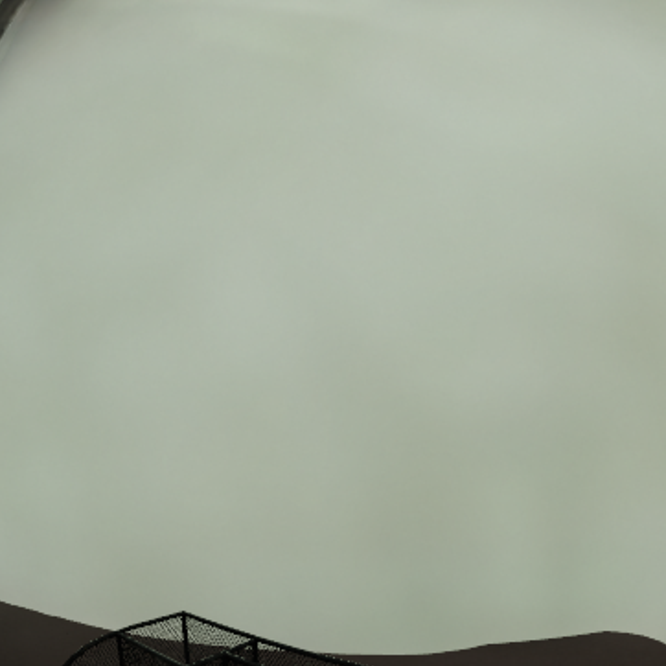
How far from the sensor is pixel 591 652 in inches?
12.89

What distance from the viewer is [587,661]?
1.015 ft

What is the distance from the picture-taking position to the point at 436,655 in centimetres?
37.2

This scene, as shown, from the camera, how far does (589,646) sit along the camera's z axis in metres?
0.341

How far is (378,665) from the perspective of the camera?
0.358 metres

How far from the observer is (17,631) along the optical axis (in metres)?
0.353

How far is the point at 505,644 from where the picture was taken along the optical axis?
0.381 metres

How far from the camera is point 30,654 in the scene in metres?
0.306

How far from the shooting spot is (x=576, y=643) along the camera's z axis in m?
0.356

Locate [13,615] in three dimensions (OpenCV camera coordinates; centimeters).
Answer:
(-42.9, 35.0, 40.0)
